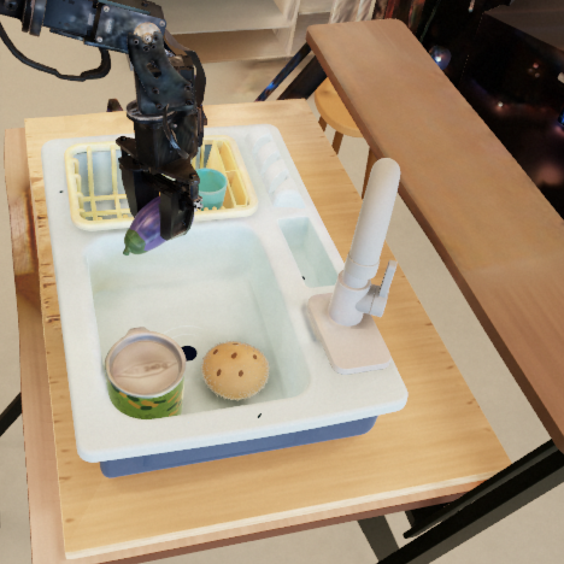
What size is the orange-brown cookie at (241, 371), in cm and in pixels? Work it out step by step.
Actual size ≈ 5.8 cm
Endpoints: (201, 371), (268, 371)
Apparent size = 268 − 201 = 67 px
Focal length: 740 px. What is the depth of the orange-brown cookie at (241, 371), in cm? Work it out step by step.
Distance from the camera = focal length × actual size / apparent size = 740 × 5.8 / 67 = 64.1 cm
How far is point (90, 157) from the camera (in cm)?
76.9
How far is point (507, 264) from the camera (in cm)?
68.3
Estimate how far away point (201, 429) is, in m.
0.55
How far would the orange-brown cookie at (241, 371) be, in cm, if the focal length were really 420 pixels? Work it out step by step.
Distance from the camera = focal length × actual size / apparent size = 420 × 5.8 / 67 = 36.4 cm
